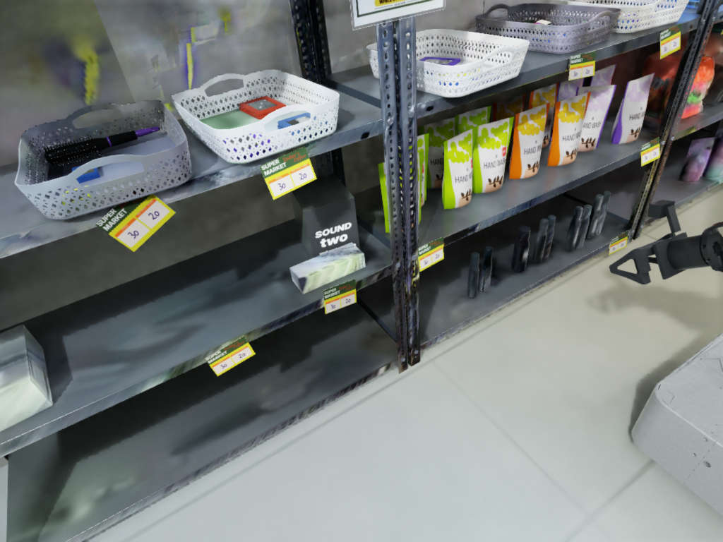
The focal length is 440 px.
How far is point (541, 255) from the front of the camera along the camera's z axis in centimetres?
165.6

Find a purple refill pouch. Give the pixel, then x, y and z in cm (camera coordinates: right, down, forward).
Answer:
(699, 154), at (152.6, -52.8, 196.5)

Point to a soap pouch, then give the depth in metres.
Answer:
[490,149], 1.291 metres

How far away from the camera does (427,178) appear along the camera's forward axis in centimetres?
141.2

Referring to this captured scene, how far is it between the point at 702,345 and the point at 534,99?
3.192 feet

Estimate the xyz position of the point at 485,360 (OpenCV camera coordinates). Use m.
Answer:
(0.410, 0.296, 1.441)

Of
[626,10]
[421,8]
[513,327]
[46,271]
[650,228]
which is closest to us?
[421,8]

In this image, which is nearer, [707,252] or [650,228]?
[707,252]

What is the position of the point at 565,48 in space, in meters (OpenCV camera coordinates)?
(0.524, -0.573, 1.119)

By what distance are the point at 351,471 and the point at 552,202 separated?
4.924ft

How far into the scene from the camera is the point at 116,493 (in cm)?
112.6

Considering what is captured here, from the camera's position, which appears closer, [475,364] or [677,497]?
[677,497]

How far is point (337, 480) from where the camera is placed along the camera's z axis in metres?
1.173

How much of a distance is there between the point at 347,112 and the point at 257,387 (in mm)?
861

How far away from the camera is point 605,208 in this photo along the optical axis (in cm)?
171.4

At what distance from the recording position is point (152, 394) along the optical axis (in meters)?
1.365

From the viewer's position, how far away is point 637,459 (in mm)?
1144

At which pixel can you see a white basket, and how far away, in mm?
[425, 85], 1025 mm

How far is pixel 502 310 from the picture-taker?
1.610m

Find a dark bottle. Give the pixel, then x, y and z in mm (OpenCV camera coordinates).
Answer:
(474, 276), at (388, 21, 1500)

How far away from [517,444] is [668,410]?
38.3cm
